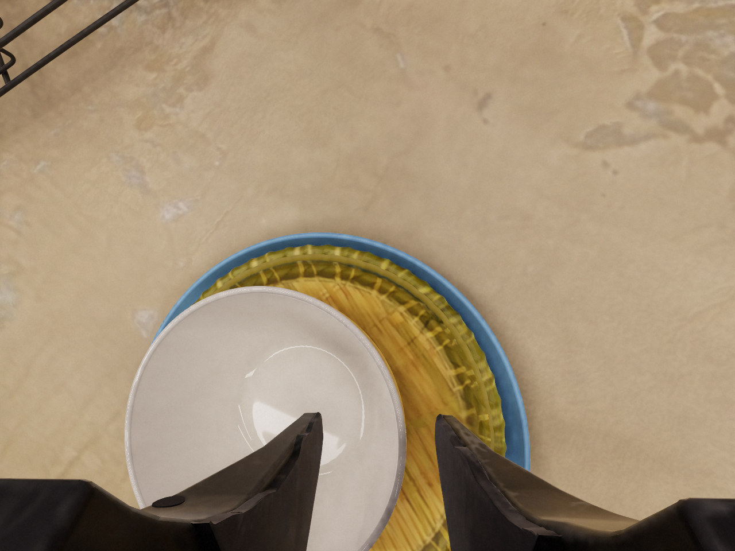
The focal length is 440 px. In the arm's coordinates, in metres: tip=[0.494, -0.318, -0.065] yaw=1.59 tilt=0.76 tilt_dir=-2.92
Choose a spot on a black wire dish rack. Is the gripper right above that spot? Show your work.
Black wire dish rack: at (31, 23)
Going straight down, the gripper lands at: (391, 392)
Error right in the image ≈ -0.193 m
Error up in the image ≈ 0.187 m
Image right, in the arm's axes = (cos(yaw), sin(yaw)) = (cos(1.59), sin(1.59)) = (-0.019, 1.000)
Image up, in the arm's axes = (-sin(yaw), cos(yaw)) = (-1.000, -0.019)
Move = error right × image right + error up × image up = -0.193 × (-0.019, 1.000) + 0.187 × (-1.000, -0.019) = (-0.183, -0.197) m
Goal = tip + move = (0.494, -0.318) + (-0.183, -0.197) = (0.311, -0.515) m
Distance to move = √((-0.183)² + (-0.197)²) = 0.269 m
Lined up (within 0.02 m)? 0.269 ≥ 0.02, so no
